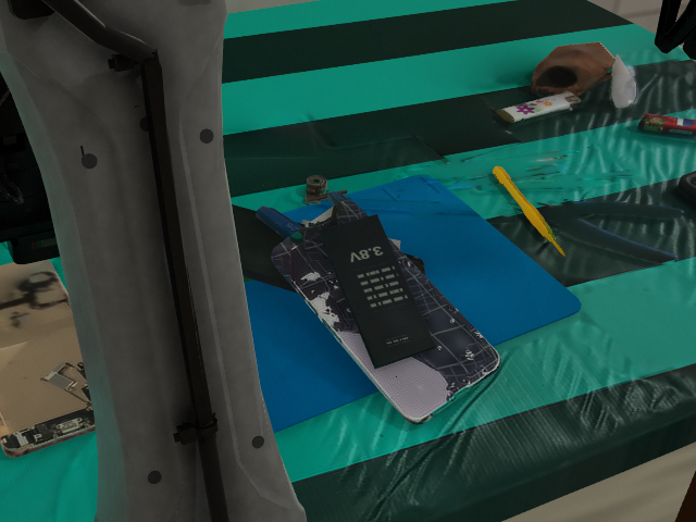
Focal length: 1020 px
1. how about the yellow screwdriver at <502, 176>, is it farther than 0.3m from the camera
Yes.
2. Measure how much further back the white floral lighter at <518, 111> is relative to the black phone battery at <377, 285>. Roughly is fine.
The white floral lighter at <518, 111> is 0.26m farther back.
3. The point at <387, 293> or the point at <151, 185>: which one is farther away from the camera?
I think the point at <387, 293>.
